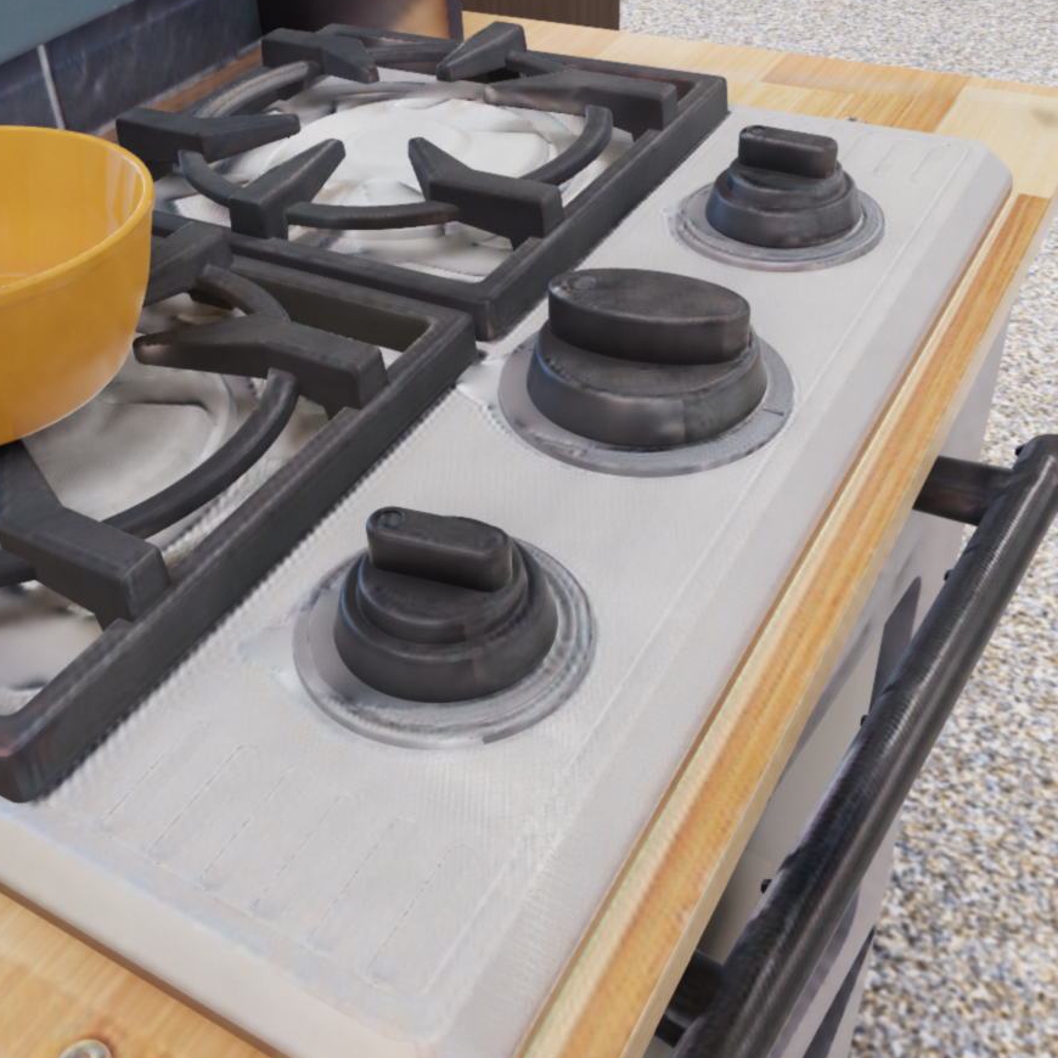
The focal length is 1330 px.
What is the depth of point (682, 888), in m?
0.190
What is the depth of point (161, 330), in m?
0.301
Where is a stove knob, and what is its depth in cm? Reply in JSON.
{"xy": [770, 193], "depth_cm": 30.3}
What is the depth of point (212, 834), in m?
0.188
